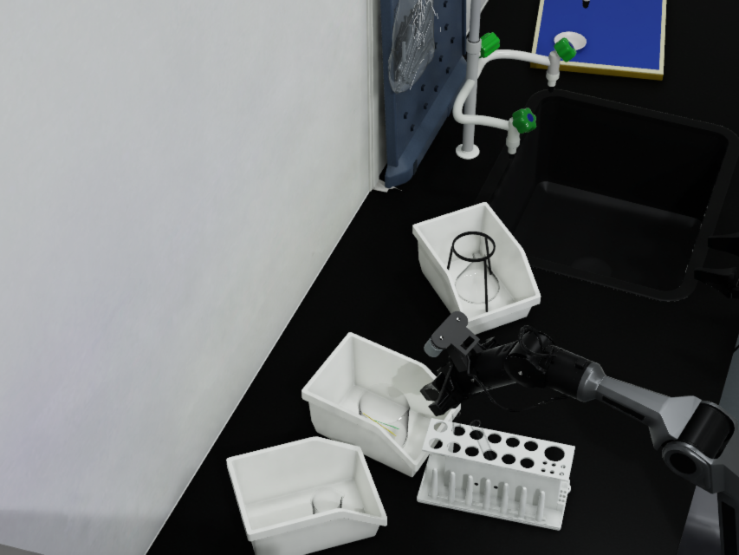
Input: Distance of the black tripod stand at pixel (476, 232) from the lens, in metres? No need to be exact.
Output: 2.4m
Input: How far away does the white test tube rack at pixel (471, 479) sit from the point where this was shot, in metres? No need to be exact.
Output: 2.1m
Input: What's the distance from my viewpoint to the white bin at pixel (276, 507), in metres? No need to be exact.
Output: 2.1m
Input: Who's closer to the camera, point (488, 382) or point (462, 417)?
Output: Point (488, 382)
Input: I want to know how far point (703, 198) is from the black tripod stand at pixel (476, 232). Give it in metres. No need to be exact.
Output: 0.8m
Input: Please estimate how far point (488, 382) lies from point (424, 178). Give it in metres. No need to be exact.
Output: 0.9m
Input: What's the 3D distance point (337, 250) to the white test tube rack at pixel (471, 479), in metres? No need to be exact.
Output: 0.7m
